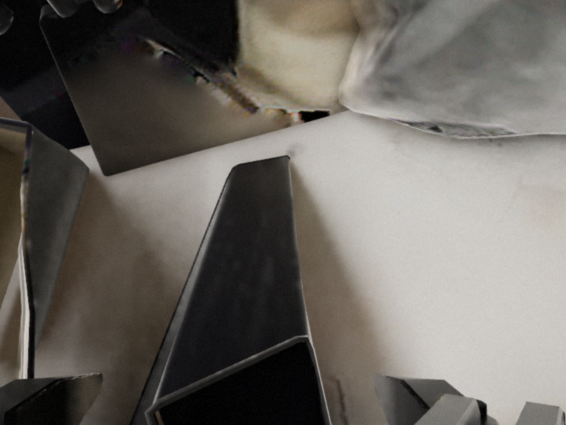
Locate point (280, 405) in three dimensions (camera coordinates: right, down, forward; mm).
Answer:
(-1, 61, 162)

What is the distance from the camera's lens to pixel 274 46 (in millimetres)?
377

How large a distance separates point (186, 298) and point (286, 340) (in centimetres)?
15.1

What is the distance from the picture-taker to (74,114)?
1.432 feet

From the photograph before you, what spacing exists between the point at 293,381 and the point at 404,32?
0.750 ft

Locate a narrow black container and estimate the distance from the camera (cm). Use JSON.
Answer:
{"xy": [259, 306], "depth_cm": 18.5}

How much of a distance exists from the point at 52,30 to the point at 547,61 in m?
0.32

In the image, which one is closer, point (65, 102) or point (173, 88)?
point (173, 88)

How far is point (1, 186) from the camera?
33.3cm

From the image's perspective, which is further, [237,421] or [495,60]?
[495,60]

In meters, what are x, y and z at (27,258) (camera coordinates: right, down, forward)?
(-0.112, 0.020, 0.222)

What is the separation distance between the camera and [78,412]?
5.69 inches

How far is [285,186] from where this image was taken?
12.78 inches

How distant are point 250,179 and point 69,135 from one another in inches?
8.51

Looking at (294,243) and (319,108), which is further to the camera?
(319,108)

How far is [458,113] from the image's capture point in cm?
34.4

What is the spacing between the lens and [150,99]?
395 mm

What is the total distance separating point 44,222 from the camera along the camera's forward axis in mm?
291
